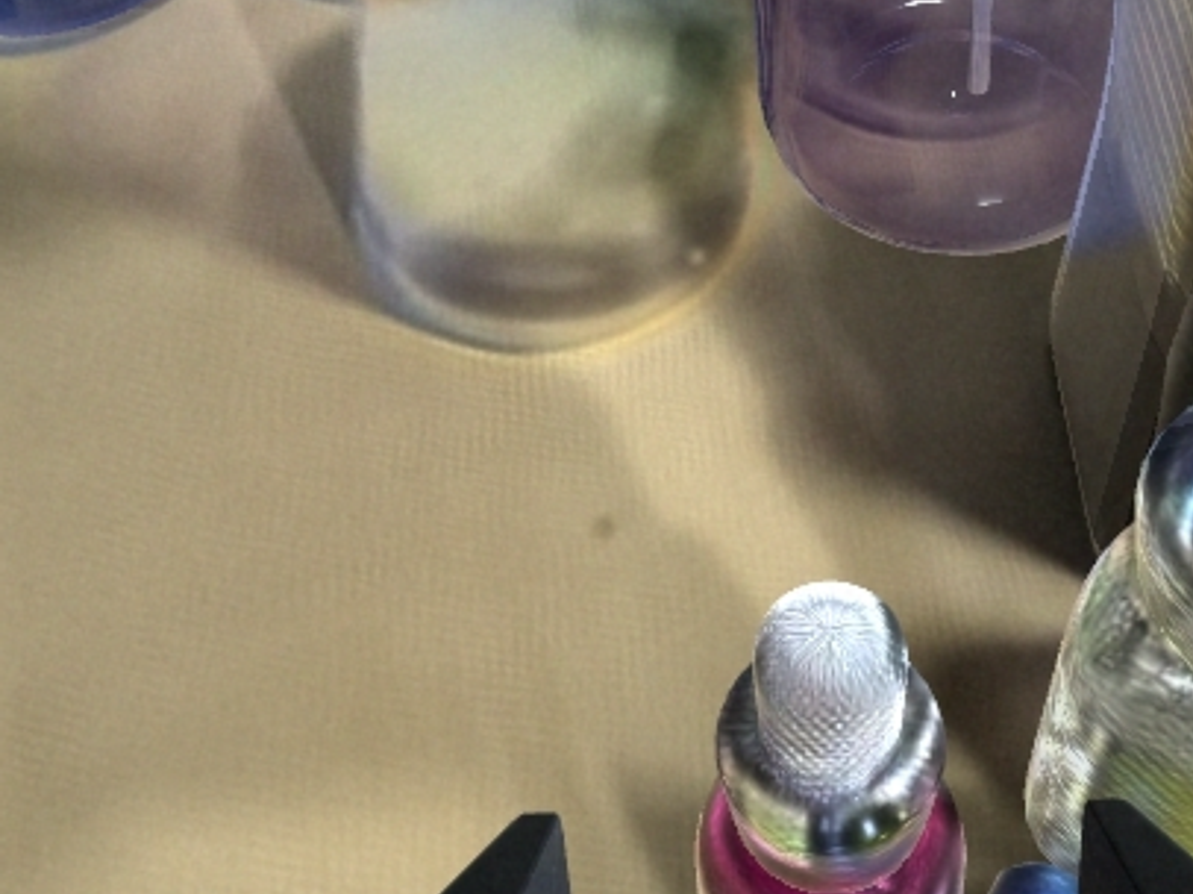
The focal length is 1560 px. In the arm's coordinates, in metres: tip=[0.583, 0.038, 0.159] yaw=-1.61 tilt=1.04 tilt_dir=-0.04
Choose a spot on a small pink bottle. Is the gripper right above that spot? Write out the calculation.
Small pink bottle: pixel (838, 792)
Spot straight below the gripper: below the image
Gap right in the image ≈ 0.002 m
Gap up in the image ≈ 0.016 m
Image right, in the arm's axes = (cos(yaw), sin(yaw)) = (cos(-1.61), sin(-1.61)) = (-0.039, -0.999)
Image up, in the arm's axes = (-sin(yaw), cos(yaw)) = (0.999, -0.039)
Move = gap right × image right + gap up × image up = 0.002 × (-0.039, -0.999) + 0.016 × (0.999, -0.039) = (0.016, -0.003) m
Target = tip + move = (0.583, 0.038) + (0.016, -0.003) = (0.599, 0.035) m
Distance to move = √(0.016² + (-0.003)²) = 0.016 m
Lined up (within 0.02 m)? 0.016 < 0.02, so yes
